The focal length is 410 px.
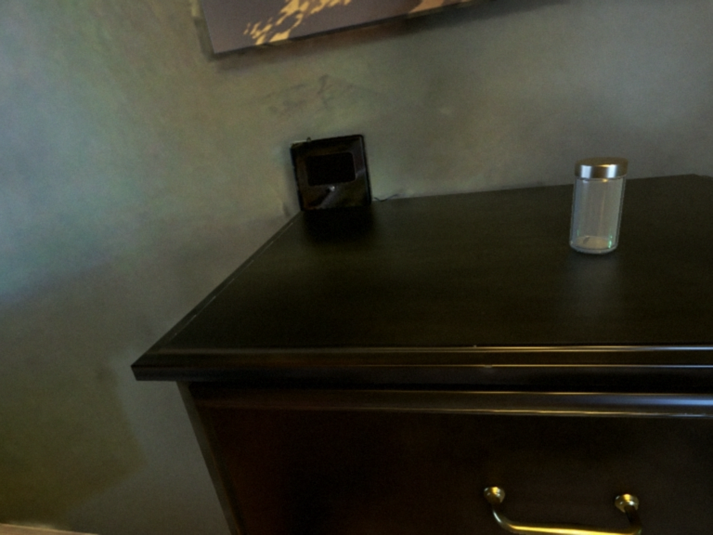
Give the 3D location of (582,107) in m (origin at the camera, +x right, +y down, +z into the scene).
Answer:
(0.355, -0.252, 0.641)

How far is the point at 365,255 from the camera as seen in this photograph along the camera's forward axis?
49.4 centimetres

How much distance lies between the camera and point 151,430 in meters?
1.136

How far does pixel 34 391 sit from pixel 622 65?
5.143ft

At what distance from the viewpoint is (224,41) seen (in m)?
0.659

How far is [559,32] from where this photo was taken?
1.994ft

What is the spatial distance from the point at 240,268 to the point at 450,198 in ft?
1.233

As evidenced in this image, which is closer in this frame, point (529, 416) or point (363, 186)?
point (529, 416)

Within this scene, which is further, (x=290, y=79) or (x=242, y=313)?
(x=290, y=79)

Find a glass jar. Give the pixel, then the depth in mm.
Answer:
[597, 230], 401 mm

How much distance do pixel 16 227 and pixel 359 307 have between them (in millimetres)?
977

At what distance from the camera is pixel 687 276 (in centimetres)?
35.1

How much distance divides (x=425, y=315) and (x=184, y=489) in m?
1.211

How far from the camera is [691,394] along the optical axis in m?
0.274

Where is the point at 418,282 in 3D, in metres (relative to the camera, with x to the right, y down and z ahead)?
(0.062, 0.015, 0.406)

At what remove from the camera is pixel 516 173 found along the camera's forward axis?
2.286 ft

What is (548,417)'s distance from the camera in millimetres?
295

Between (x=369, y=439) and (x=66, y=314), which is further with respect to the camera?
(x=66, y=314)
